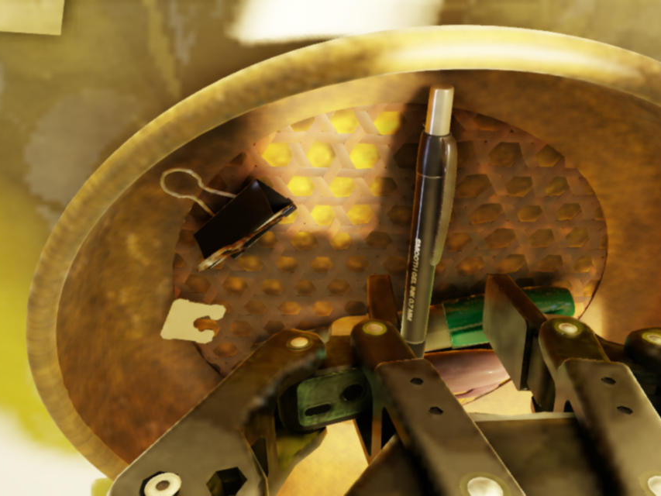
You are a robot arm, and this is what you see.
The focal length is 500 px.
1. Distance of the black binder clip at pixel <241, 225> relative to the point at <480, 401>?
~166 millimetres
2. Say whether the black binder clip at pixel <241, 225> sits closer to the lens than the bread tag at pixel <176, 328> does. Write 1 for yes and 0 for no.
1
3. Which is farther from the spot the photo was taken from, the point at <99, 400> or the black gel pen at pixel <428, 232>?
the point at <99, 400>
4. i need the depth for the point at <124, 346>
~206 millimetres
5. Camera-wise, the point at <419, 234> or the point at <480, 283>, which is closer?
the point at <419, 234>
6. Of the point at <480, 401> and the point at <519, 165>, which is a longer way from the camera?
the point at <480, 401>
